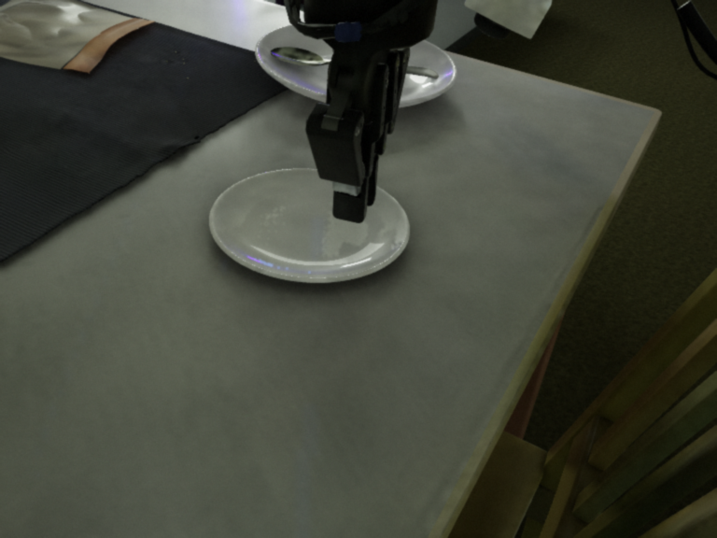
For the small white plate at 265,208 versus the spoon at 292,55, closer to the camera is the small white plate.
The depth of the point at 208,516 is 34.8 cm.
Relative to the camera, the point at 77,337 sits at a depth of 43.2 cm.
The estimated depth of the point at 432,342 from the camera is 45.6 cm.
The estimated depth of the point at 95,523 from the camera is 34.0 cm.
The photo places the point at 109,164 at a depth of 58.1 cm.
